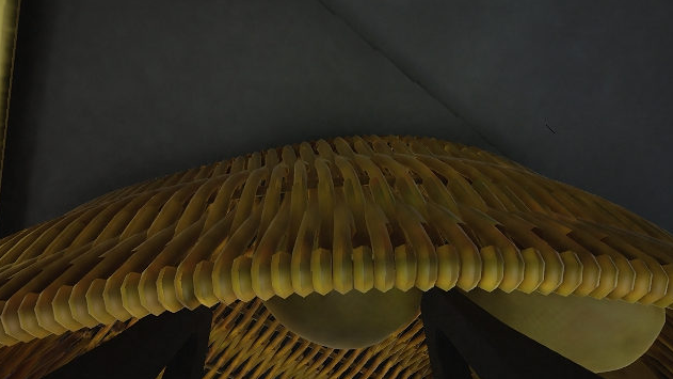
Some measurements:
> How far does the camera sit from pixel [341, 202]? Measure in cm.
Looks like 7.8 cm.
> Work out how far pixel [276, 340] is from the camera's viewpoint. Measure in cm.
Looks like 16.2 cm.
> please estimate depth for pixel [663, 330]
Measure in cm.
Around 13.6 cm.
